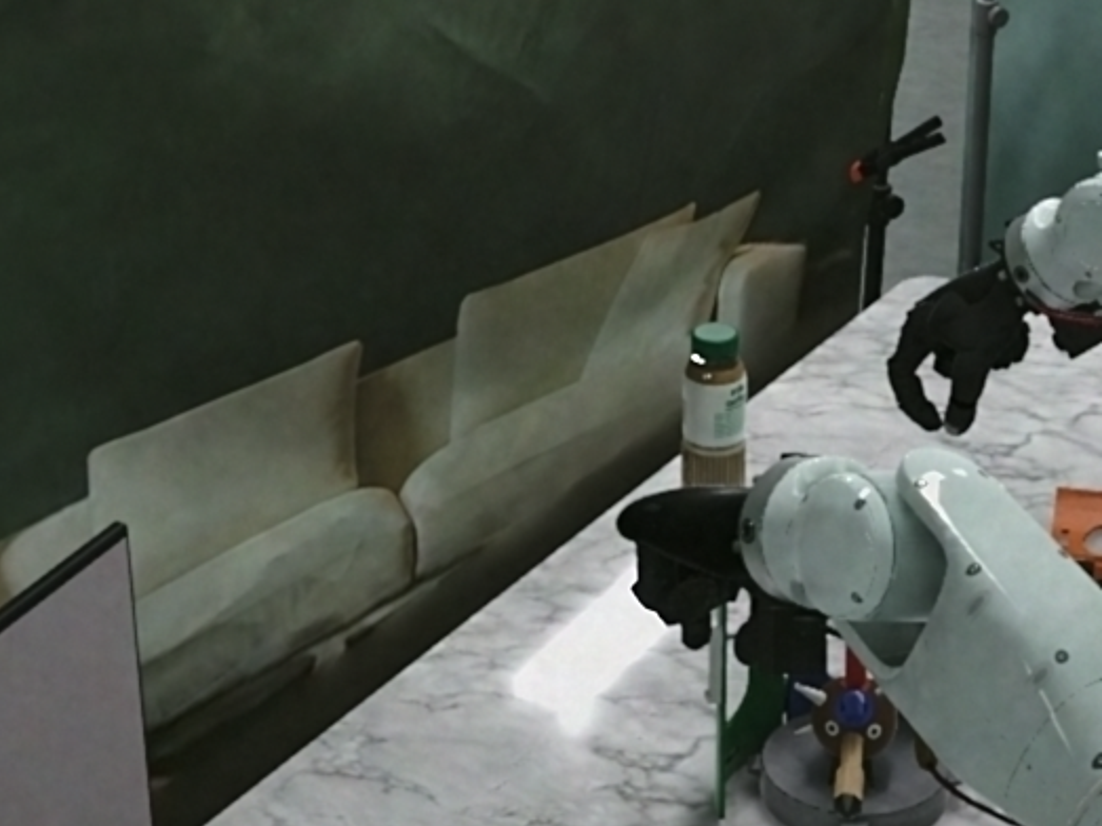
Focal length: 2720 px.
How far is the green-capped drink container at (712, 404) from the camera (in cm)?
223.7
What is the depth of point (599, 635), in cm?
213.6
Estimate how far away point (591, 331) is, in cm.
256.0
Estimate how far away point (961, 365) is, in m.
2.073
